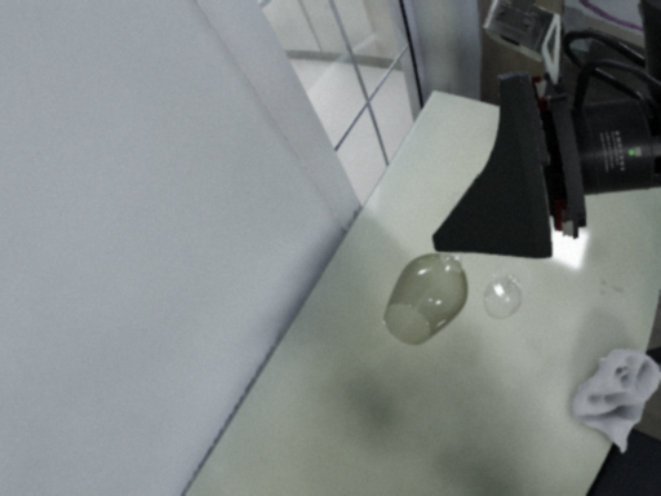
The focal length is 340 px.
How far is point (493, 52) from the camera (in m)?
1.21
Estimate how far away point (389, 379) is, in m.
0.50
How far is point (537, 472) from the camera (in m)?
0.36
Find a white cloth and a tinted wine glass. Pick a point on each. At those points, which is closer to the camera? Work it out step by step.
White cloth: pixel (620, 411), depth ≈ 33.9 cm
Tinted wine glass: pixel (425, 305), depth ≈ 24.6 cm
Comparison: 24.6 < 33.9
Closer: tinted wine glass
